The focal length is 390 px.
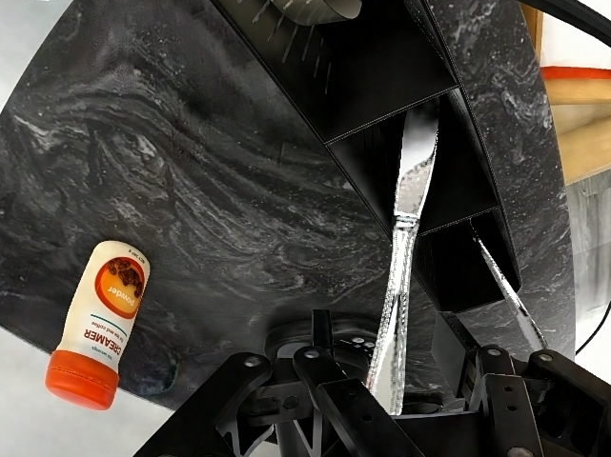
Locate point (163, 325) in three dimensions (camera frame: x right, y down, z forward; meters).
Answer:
(-0.213, 0.142, 0.541)

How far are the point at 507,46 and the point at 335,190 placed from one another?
0.18 meters

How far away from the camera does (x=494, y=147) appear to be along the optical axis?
27.5 centimetres

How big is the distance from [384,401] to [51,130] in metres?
0.33

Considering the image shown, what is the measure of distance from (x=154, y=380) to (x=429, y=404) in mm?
531

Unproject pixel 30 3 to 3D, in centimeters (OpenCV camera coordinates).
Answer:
(-55.0, -45.2, 54.5)

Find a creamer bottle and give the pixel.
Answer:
[93, 336]

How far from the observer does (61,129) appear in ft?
0.93

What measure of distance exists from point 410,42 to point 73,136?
278 millimetres

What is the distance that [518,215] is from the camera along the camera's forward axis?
1.073ft

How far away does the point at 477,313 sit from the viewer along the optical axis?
46.4cm

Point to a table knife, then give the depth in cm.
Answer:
(406, 195), 19.1 cm

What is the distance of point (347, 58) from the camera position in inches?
7.77

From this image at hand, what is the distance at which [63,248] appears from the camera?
414 millimetres

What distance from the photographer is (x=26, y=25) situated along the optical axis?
20.99 inches

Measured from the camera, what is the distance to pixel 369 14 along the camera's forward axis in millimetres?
192

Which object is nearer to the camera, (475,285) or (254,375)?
(254,375)

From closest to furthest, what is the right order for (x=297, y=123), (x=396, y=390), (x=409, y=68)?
(x=409, y=68)
(x=396, y=390)
(x=297, y=123)

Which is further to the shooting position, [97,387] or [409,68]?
[97,387]
